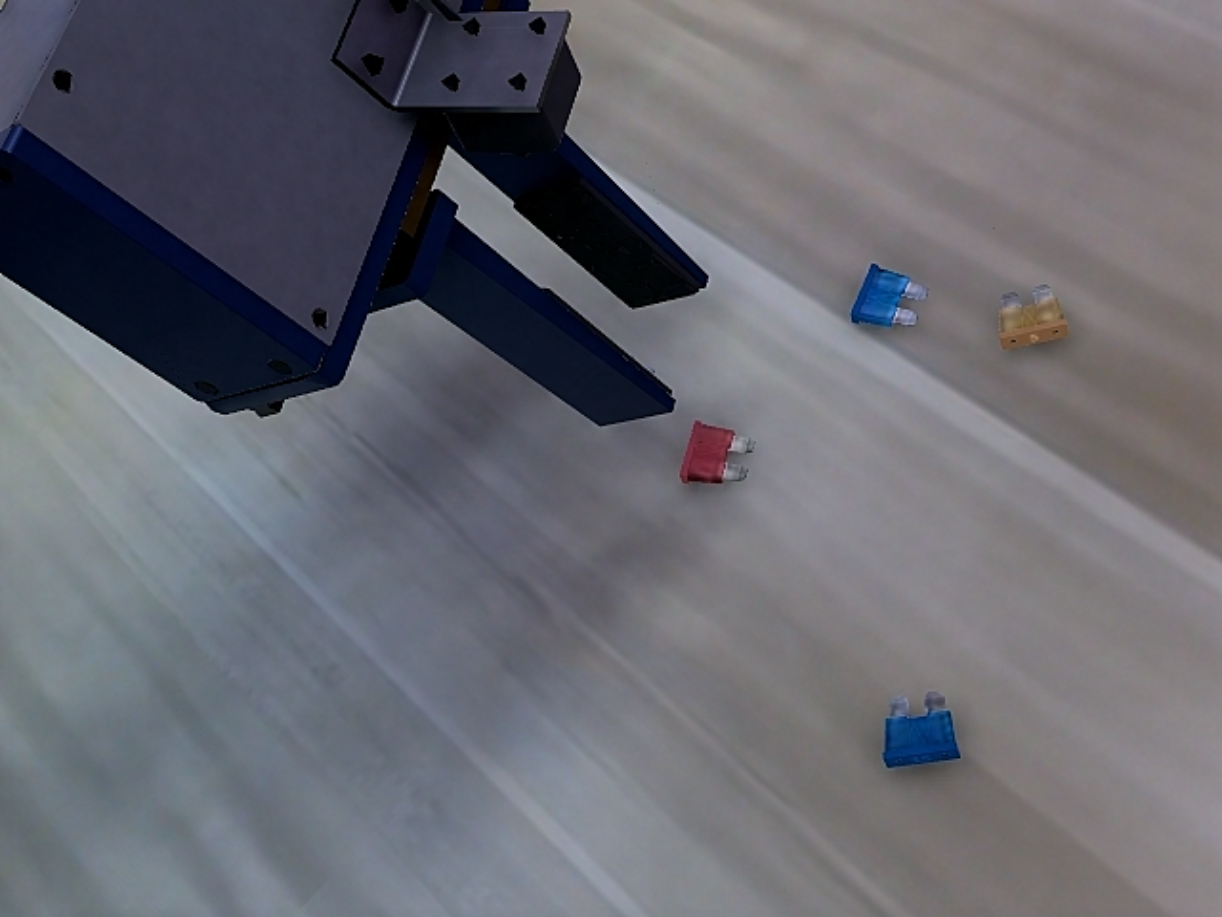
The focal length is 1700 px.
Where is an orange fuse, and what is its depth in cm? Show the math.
Pixel: (1026, 318)
Opposite edges: (998, 323), (1061, 309)
Apparent size = sqrt((1061 - 998)**2 + (323 - 309)**2) = 65 px
Physical size ~ 1.8 cm
Depth = focal length * physical size / apparent size = 1700 * 1.8 / 65 = 47.1 cm
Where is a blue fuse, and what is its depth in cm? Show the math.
Pixel: (927, 732)
Opposite edges: (884, 733), (952, 724)
Apparent size = sqrt((952 - 884)**2 + (733 - 724)**2) = 69 px
Physical size ~ 1.7 cm
Depth = focal length * physical size / apparent size = 1700 * 1.7 / 69 = 41.9 cm
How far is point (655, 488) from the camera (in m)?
0.504
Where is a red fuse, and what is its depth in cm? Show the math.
Pixel: (707, 449)
Opposite edges: (687, 450), (748, 468)
Apparent size = sqrt((748 - 687)**2 + (468 - 450)**2) = 64 px
Physical size ~ 1.9 cm
Depth = focal length * physical size / apparent size = 1700 * 1.9 / 64 = 50.5 cm
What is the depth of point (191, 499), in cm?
56.4
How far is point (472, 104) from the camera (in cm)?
36.5
